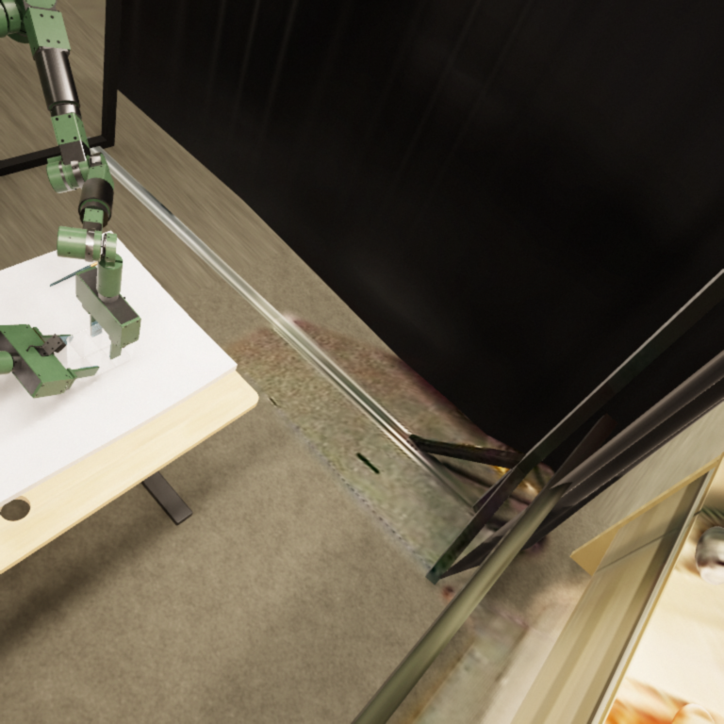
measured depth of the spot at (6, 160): 2.57 m.
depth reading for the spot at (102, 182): 1.32 m.
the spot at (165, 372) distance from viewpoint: 1.50 m.
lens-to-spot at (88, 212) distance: 1.23 m.
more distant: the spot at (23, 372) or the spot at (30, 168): The spot at (30, 168).
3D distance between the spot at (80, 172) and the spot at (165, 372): 0.46 m.
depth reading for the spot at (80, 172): 1.39 m.
